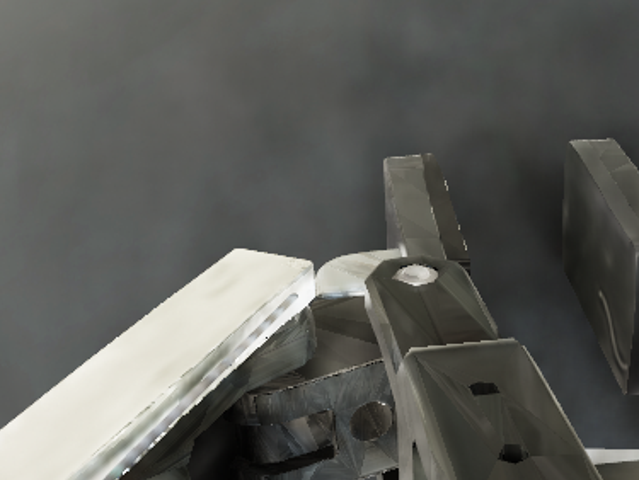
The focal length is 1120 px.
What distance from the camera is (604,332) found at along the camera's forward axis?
0.496 ft

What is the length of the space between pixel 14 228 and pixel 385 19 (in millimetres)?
85

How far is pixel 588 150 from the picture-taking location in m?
0.160

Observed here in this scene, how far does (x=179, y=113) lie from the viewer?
0.229 meters

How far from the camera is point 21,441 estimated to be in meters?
0.093

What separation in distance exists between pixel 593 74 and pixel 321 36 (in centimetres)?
5.8

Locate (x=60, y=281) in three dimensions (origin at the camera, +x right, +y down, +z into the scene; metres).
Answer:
(-0.049, 0.008, 0.213)

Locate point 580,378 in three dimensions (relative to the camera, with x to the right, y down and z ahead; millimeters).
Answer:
(38, 20, 164)

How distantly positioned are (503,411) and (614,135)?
0.105 meters

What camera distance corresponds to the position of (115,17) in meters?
0.255

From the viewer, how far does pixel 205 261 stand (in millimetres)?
203

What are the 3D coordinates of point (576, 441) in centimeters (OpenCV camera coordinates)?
(2.0, 1.6, 8.9)

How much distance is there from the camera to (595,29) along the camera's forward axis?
0.202 m

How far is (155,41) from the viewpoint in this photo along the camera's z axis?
0.804 ft

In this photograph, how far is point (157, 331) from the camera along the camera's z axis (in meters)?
0.108
